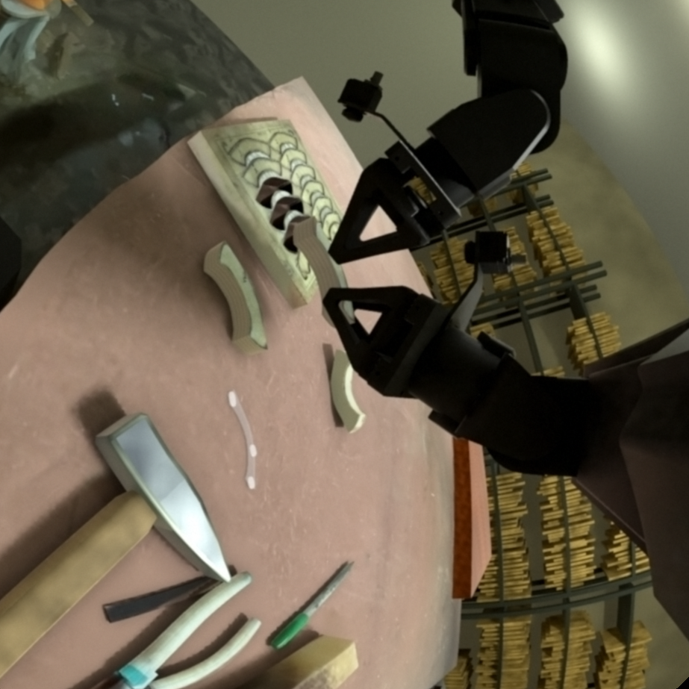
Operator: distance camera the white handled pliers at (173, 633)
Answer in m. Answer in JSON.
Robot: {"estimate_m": 0.128}
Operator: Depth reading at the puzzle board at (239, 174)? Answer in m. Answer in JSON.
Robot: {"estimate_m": 0.292}
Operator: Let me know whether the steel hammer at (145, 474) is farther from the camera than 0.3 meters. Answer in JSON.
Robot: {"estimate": false}
